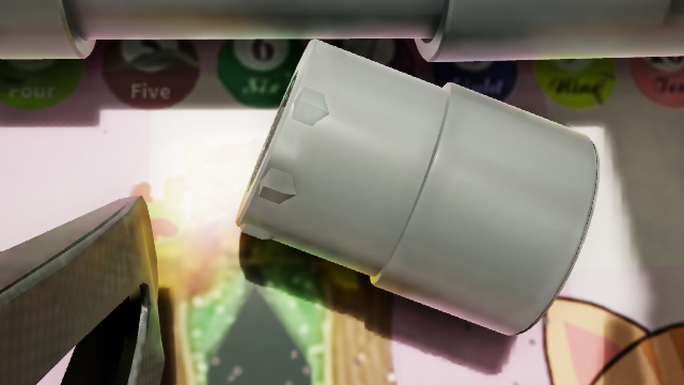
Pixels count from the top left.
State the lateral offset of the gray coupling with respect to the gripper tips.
0.006 meters left.

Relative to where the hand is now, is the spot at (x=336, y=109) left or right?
Left.

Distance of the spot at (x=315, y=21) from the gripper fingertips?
About 0.038 meters.

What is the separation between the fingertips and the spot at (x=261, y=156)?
About 0.035 meters.

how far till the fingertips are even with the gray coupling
About 0.007 meters.

